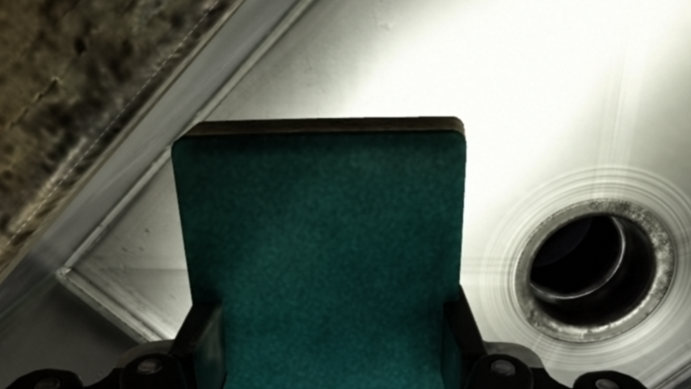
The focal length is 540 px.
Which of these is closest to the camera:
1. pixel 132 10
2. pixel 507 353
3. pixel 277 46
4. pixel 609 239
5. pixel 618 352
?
pixel 507 353

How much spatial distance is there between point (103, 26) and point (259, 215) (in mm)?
89

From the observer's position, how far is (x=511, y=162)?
1.152 feet

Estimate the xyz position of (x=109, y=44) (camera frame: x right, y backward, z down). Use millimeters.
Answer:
(-75, -172, -48)

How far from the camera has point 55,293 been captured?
35.0 centimetres

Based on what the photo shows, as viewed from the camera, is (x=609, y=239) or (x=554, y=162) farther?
(x=609, y=239)

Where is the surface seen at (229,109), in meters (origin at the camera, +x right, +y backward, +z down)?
(-0.072, -0.335, -0.053)

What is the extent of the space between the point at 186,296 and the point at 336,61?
7.56 inches

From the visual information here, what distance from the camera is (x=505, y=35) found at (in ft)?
1.07

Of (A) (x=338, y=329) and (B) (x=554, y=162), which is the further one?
(B) (x=554, y=162)

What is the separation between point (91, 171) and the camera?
19.9cm

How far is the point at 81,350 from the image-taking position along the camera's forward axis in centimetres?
33.3

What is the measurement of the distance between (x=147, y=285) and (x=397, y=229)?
0.948 feet

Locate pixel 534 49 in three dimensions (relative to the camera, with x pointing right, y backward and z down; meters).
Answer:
(0.115, -0.328, -0.088)

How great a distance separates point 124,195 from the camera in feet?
1.13

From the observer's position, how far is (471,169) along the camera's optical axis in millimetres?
352

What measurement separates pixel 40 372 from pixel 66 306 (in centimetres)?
27.3

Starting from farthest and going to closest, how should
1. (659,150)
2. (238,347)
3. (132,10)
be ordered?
1. (659,150)
2. (132,10)
3. (238,347)

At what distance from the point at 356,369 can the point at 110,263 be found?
0.28m

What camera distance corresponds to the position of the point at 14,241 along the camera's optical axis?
0.19 m

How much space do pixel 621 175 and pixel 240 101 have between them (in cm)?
25.3

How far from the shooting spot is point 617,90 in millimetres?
337

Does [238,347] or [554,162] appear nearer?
[238,347]
